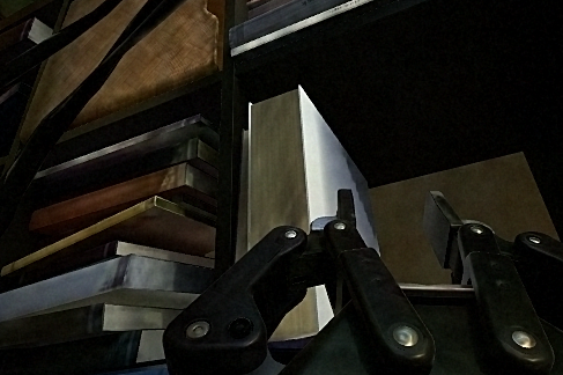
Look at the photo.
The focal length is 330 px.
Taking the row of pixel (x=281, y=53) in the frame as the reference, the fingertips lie below it.
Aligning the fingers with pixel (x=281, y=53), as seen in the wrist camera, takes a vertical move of 0.074 m up.
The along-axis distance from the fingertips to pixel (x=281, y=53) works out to 0.204 m.
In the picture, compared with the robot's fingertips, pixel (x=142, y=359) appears lower.
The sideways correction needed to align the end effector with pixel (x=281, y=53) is 0.082 m left.
